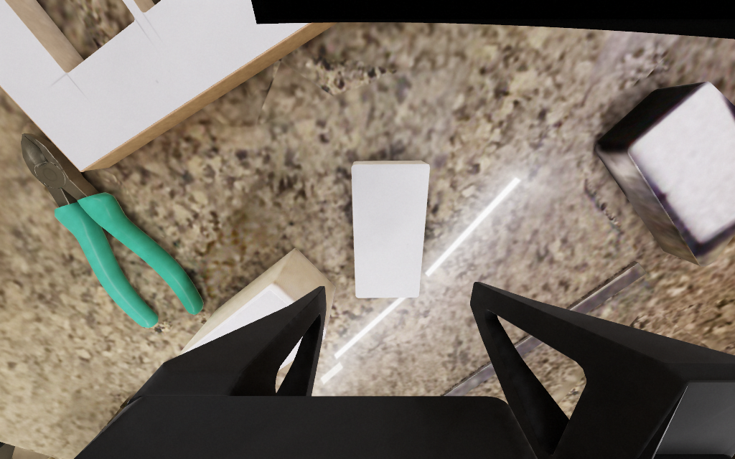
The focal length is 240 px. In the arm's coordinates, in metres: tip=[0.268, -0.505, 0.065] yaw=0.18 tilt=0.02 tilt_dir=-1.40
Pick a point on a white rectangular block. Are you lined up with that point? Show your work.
White rectangular block: at (390, 252)
Where the gripper would land: (389, 249)
Gap right in the image ≈ 0.001 m
Gap up in the image ≈ -0.002 m
Image right, in the arm's axes = (cos(yaw), sin(yaw)) = (cos(0.18), sin(0.18)) = (0.984, 0.179)
Image up, in the arm's axes = (-sin(yaw), cos(yaw)) = (-0.179, 0.984)
Move = gap right × image right + gap up × image up = 0.001 × (0.984, 0.179) + (-0.002) × (-0.179, 0.984) = (0.001, -0.002) m
New position = tip + move = (0.268, -0.505) + (0.001, -0.002) = (0.269, -0.507) m
Length of the move = √(0.001² + (-0.002)²) = 0.002 m
Lined up (within 0.02 m)? 0.002 < 0.02, so yes
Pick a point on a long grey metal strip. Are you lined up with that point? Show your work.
Long grey metal strip: at (634, 275)
Where the gripper would land: (389, 249)
Gap right in the image ≈ 0.204 m
Gap up in the image ≈ -0.031 m
Image right, in the arm's axes = (cos(yaw), sin(yaw)) = (cos(0.18), sin(0.18)) = (0.984, 0.179)
Image up, in the arm's axes = (-sin(yaw), cos(yaw)) = (-0.179, 0.984)
Move = gap right × image right + gap up × image up = 0.204 × (0.984, 0.179) + (-0.031) × (-0.179, 0.984) = (0.206, 0.006) m
New position = tip + move = (0.268, -0.505) + (0.206, 0.006) = (0.474, -0.499) m
Length of the move = √(0.206² + 0.006²) = 0.206 m
Lined up (within 0.02 m)? 0.206 ≥ 0.02, so no
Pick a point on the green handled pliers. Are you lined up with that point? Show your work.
Green handled pliers: at (70, 186)
Where the gripper would land: (389, 249)
Gap right in the image ≈ -0.215 m
Gap up in the image ≈ 0.044 m
Image right, in the arm's axes = (cos(yaw), sin(yaw)) = (cos(0.18), sin(0.18)) = (0.984, 0.179)
Image up, in the arm's axes = (-sin(yaw), cos(yaw)) = (-0.179, 0.984)
Move = gap right × image right + gap up × image up = -0.215 × (0.984, 0.179) + 0.044 × (-0.179, 0.984) = (-0.219, 0.005) m
New position = tip + move = (0.268, -0.505) + (-0.219, 0.005) = (0.049, -0.500) m
Length of the move = √((-0.219)² + 0.005²) = 0.219 m
Lined up (within 0.02 m)? 0.219 ≥ 0.02, so no
